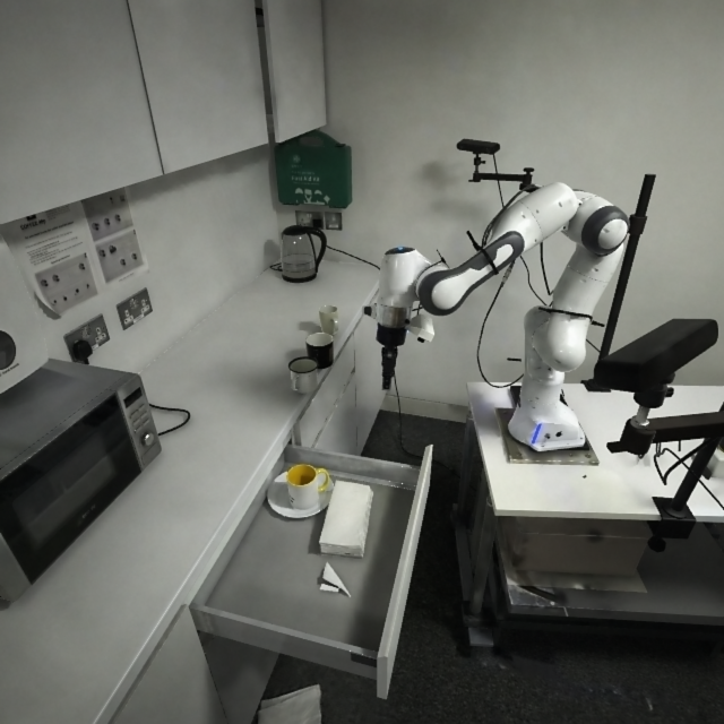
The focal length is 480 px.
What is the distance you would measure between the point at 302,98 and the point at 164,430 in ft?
4.302

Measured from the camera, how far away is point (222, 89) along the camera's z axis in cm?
134.2

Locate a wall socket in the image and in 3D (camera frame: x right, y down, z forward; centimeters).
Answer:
[96, 339], at (-76.6, -6.4, 139.7)

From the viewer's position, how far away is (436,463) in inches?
98.21

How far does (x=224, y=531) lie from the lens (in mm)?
1075

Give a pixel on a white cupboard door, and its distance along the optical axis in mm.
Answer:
[207, 87], 1276 mm

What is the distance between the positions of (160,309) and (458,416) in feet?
5.670

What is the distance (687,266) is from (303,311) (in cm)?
163.5

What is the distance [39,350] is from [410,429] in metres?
1.968

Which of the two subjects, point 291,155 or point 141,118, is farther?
point 291,155

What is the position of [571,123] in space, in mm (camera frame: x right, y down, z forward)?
(827, -939, 1907)

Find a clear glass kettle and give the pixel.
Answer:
(292,236)

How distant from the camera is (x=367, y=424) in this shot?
7.913 ft

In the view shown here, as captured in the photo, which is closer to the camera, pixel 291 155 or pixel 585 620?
pixel 585 620

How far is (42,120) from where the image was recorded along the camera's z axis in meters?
0.842

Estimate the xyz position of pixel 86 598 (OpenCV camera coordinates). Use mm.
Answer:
(-521, 448, 915)

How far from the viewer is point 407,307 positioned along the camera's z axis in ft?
3.749

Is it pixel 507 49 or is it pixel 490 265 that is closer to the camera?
pixel 490 265

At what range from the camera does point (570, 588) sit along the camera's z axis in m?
1.534

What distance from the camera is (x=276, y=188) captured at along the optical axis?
93.02 inches

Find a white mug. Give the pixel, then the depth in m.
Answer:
(306, 474), 1.369 m
